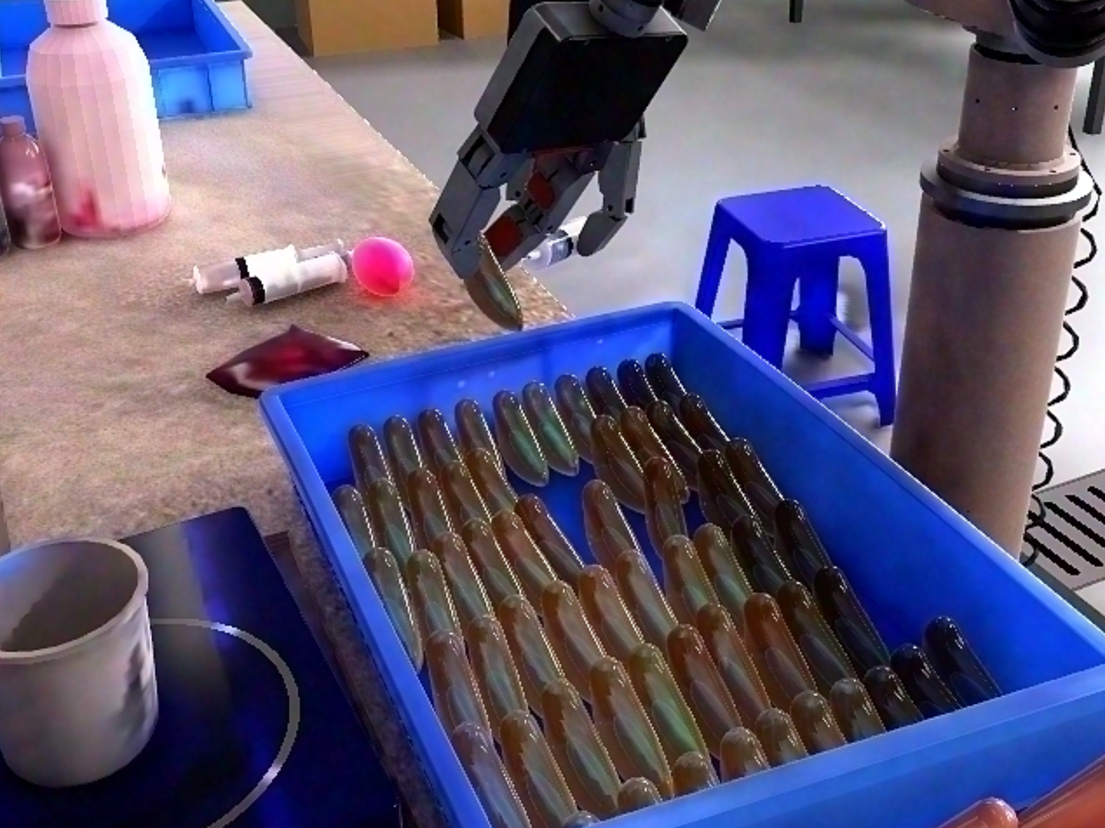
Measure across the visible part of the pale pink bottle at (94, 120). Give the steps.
Actual span ≈ 26.3 cm
Edges: (79, 24), (114, 237)
Apparent span = √((114 − 79)² + (237 − 24)²) = 216 px
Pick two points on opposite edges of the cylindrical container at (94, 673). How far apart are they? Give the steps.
Actual span ≈ 14.6 cm
Edges: (24, 547), (121, 768)
Apparent span = √((121 − 24)² + (768 − 547)²) = 241 px
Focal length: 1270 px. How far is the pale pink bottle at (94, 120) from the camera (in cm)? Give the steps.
Distance from the camera = focal length × actual span ÷ apparent span = 1270 × 26.3 ÷ 216 = 154.6 cm
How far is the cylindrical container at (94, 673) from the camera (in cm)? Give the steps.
Distance from the camera = focal length × actual span ÷ apparent span = 1270 × 14.6 ÷ 241 = 76.9 cm
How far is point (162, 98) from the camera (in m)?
2.026
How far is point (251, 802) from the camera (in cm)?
73.8
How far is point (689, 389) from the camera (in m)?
1.174
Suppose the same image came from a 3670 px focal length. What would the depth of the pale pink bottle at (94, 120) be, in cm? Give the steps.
Distance from the camera = focal length × actual span ÷ apparent span = 3670 × 26.3 ÷ 216 = 446.9 cm
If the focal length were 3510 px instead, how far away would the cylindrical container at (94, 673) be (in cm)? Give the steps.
Distance from the camera = focal length × actual span ÷ apparent span = 3510 × 14.6 ÷ 241 = 212.6 cm
